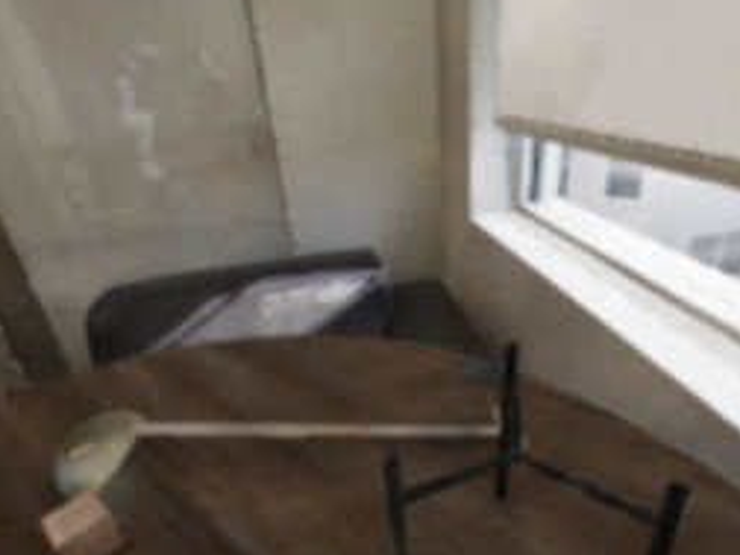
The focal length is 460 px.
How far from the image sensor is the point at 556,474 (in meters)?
0.179

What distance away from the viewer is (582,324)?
877mm

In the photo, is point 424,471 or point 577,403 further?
point 577,403

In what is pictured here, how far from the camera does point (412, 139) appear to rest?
5.371 ft

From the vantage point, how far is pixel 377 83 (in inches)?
61.07

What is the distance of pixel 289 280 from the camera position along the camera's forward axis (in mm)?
1438

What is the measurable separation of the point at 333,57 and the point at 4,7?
0.926 metres

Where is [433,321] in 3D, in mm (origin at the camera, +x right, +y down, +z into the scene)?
(193, 138, 1368)

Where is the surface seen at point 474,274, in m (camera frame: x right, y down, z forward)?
(0.338, -0.003, 1.471)

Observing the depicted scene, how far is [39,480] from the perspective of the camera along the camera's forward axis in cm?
32.9

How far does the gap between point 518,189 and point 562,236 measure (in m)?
0.272

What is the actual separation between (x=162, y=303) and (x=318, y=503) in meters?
1.252

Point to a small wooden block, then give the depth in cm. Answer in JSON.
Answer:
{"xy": [71, 535], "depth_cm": 24.8}

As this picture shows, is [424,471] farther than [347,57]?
No

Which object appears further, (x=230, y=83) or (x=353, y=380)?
(x=230, y=83)

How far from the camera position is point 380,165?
65.16 inches

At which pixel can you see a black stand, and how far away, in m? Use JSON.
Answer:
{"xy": [662, 532], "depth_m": 0.154}

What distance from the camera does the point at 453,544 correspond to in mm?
252

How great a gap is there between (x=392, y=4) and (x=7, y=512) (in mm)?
1571
